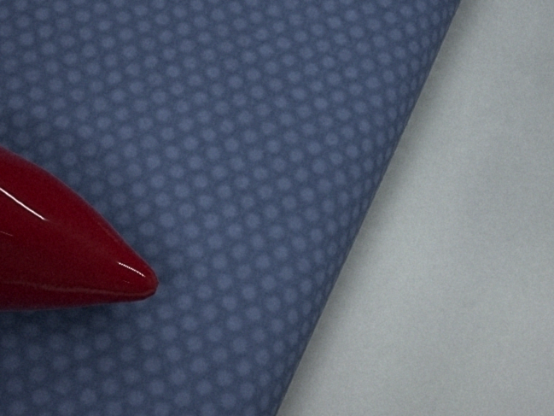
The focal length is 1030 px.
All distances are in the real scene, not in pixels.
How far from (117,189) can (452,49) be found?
0.13 m

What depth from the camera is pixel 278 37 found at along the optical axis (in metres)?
0.29

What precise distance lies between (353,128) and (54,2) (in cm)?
9.2

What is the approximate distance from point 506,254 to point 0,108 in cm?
15.3

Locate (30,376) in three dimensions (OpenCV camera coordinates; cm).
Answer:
(-6.0, 4.1, 25.4)

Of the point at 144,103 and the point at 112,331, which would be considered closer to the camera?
the point at 112,331

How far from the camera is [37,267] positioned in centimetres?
23.5

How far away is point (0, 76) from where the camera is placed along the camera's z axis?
283 millimetres

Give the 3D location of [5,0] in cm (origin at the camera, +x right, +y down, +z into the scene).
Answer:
(-7.7, -5.9, 29.2)

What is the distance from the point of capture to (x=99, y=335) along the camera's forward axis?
25.9 cm

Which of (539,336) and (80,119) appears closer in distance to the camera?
(80,119)

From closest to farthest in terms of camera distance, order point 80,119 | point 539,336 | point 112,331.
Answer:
1. point 112,331
2. point 80,119
3. point 539,336

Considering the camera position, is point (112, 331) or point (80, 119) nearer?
point (112, 331)

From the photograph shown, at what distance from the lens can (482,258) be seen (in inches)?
12.21

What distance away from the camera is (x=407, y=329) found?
0.30 meters

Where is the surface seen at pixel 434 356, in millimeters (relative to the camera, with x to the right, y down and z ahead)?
(45, 43, 298)

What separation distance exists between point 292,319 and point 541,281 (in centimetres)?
8.6

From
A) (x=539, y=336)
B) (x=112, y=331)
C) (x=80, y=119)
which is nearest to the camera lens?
(x=112, y=331)

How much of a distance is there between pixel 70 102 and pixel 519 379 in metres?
0.15

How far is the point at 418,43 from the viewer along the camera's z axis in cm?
30.2

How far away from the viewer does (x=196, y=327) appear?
261 millimetres

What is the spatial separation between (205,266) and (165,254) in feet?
0.04

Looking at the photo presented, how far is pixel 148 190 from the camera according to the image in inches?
10.78
